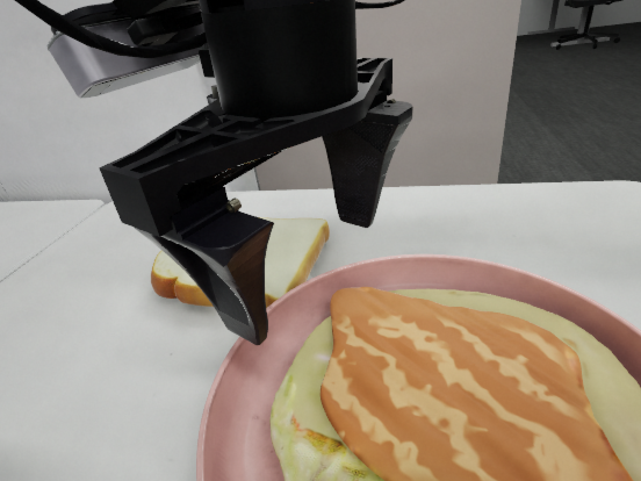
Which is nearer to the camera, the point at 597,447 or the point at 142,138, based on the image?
the point at 597,447

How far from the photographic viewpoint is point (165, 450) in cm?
20.1

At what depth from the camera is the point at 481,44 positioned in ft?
3.276

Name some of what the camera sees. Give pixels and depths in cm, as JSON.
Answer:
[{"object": "bacon rasher", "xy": [427, 373], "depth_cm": 18.7}]

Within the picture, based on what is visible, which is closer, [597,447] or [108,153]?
[597,447]

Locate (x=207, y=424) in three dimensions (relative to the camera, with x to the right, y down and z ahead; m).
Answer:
(-0.050, 0.081, 0.171)

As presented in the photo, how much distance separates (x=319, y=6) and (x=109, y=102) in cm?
42.1

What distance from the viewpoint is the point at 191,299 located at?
28.9 centimetres

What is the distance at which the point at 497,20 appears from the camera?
0.967 metres

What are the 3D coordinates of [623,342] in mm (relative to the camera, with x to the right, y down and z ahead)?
(147, 49, 194)

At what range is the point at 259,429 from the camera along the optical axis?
19.7 cm

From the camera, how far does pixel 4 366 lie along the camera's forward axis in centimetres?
26.6

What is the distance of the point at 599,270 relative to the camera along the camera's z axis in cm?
27.8

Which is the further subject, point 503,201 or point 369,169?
point 503,201

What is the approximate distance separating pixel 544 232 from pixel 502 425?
211mm

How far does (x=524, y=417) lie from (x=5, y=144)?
0.633 metres

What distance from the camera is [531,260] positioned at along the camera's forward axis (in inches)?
11.63

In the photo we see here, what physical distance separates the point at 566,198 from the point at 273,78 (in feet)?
1.101
